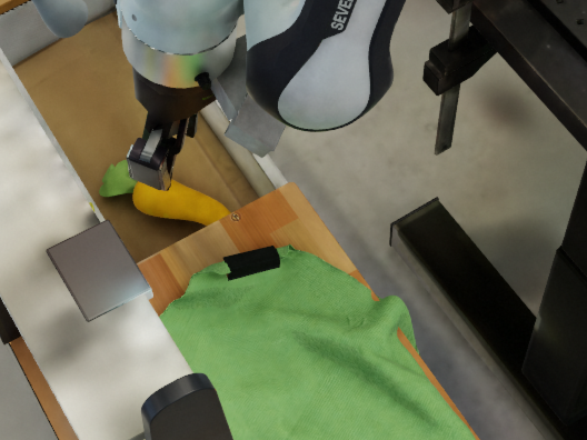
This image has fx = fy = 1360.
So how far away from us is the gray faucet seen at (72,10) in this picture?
about 112 cm
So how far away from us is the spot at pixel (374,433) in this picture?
about 108 cm
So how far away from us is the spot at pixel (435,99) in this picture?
about 194 cm
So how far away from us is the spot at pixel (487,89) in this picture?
about 194 cm
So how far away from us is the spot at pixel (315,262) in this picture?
about 116 cm
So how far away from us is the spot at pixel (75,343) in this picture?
about 61 cm
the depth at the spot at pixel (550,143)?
about 189 cm
